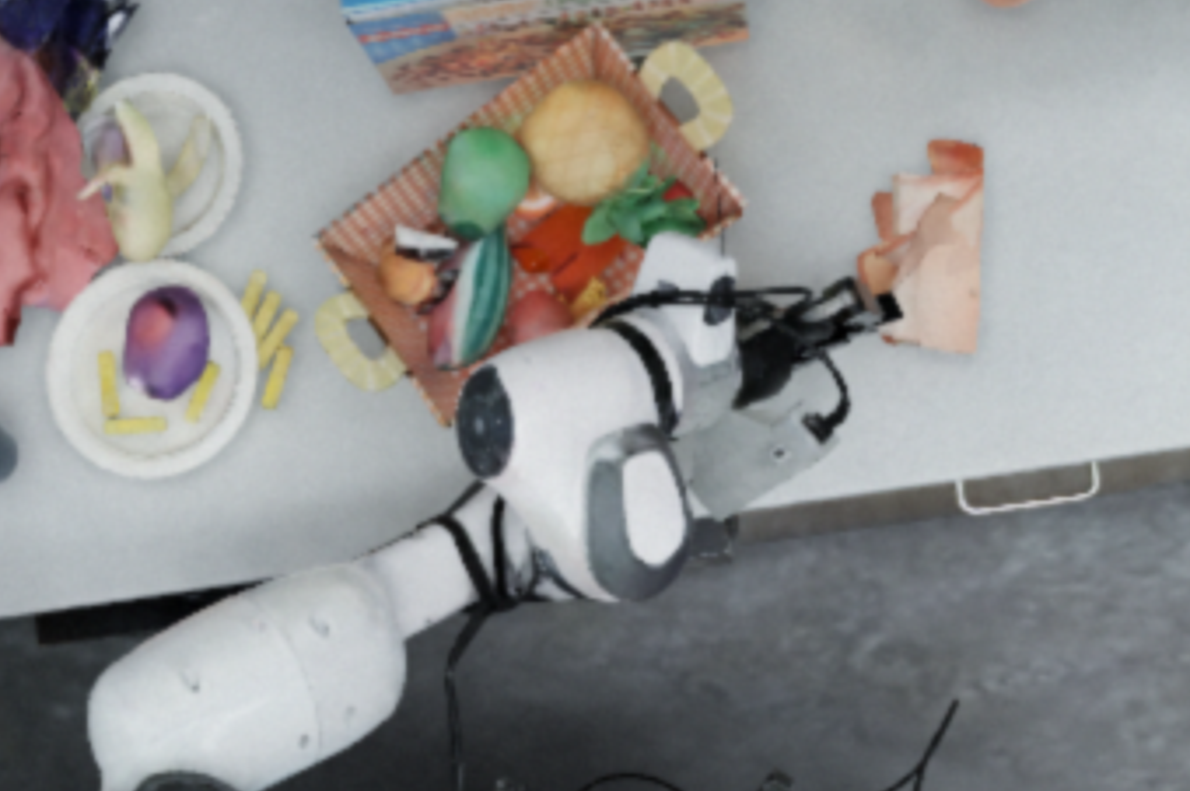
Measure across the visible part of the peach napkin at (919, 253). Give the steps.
Real span ≈ 13.2 cm
Opposite edges: (916, 346), (923, 175)
Span in pixels = √((923 - 916)² + (346 - 175)²) = 171 px
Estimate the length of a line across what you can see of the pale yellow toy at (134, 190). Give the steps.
Real span ≈ 10.3 cm
Opposite edges: (121, 251), (150, 123)
Span in pixels = √((150 - 121)² + (251 - 123)²) = 131 px
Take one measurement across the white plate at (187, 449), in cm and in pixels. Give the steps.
Real span ≈ 18.2 cm
Opposite edges: (74, 447), (230, 290)
Span in pixels = √((230 - 74)² + (447 - 290)²) = 221 px
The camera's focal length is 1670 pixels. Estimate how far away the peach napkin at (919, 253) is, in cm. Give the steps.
Depth = focal length · real span / span in pixels = 1670 · 13.2 / 171 = 128.9 cm
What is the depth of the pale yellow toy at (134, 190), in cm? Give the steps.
Depth = focal length · real span / span in pixels = 1670 · 10.3 / 131 = 131.3 cm
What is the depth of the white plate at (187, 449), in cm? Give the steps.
Depth = focal length · real span / span in pixels = 1670 · 18.2 / 221 = 137.5 cm
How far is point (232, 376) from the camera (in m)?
1.364
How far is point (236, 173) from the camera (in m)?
1.353
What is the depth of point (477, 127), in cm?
122.4
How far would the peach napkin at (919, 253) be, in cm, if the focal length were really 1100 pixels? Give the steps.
Depth = focal length · real span / span in pixels = 1100 · 13.2 / 171 = 84.9 cm
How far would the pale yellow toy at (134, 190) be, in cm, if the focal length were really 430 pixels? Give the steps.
Depth = focal length · real span / span in pixels = 430 · 10.3 / 131 = 33.8 cm
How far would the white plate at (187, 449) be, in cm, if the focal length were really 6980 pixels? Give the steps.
Depth = focal length · real span / span in pixels = 6980 · 18.2 / 221 = 574.8 cm
